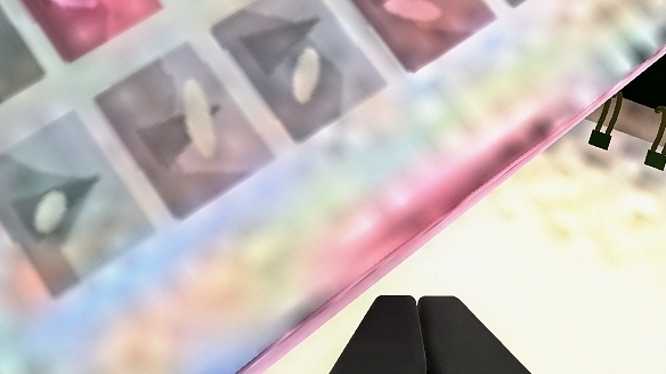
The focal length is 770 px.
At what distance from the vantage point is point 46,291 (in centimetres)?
7.1

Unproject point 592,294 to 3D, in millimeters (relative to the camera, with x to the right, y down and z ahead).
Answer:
(37, 15, 109)

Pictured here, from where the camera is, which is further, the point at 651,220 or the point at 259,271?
the point at 651,220

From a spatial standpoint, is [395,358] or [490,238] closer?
[395,358]

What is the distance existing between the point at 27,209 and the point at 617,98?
0.083m

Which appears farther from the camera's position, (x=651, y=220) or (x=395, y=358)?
(x=651, y=220)

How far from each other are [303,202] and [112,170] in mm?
18

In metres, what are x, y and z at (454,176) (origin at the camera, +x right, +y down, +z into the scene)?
(0.012, -0.001, 0.075)

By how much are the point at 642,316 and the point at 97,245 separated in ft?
0.250

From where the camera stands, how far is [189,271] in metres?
0.072

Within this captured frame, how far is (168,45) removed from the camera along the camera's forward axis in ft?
0.254

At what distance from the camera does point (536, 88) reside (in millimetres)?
78

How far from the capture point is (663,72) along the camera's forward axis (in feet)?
0.405

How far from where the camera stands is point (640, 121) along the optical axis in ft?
0.386

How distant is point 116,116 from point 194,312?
2.1cm

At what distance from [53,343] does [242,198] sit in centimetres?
2.1

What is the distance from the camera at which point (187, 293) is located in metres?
0.071

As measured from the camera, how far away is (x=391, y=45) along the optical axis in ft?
0.257

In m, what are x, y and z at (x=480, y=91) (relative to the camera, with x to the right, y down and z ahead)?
(0.015, -0.010, 0.077)

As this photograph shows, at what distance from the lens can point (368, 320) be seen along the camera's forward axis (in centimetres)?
7.4
